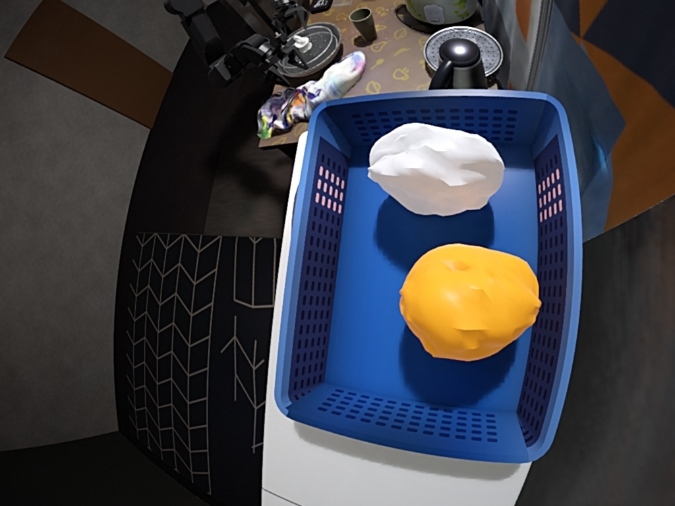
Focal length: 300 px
What's the z-distance of point (195, 343) from the camera?
A. 186.7 cm B. 62.6 cm C. 36.2 cm D. 108.1 cm
Answer: A.
What is the depth value of the cup at pixel (367, 29)?
A. 38.2 cm B. 163.9 cm C. 18.4 cm D. 79.1 cm
Answer: D.
Need depth of the yellow-orange bag at pixel (465, 280) from the camera.
A. 30.4 cm B. 20.2 cm
Answer: B.
Can you tell me whether point (338, 487) or point (247, 51) is closer to the camera?
A. point (338, 487) B. point (247, 51)
Answer: A.
How far does the white bag at pixel (437, 167) lie from the point of view of this shot?
A. 39.4 cm B. 8.8 cm C. 23.8 cm D. 14.4 cm
Answer: C.
I need the actual distance from the yellow-orange bag at pixel (465, 280) to the colourful cloth at pixel (307, 99), not the on-screen one.
A. 80.2 cm B. 172.0 cm
Answer: A.
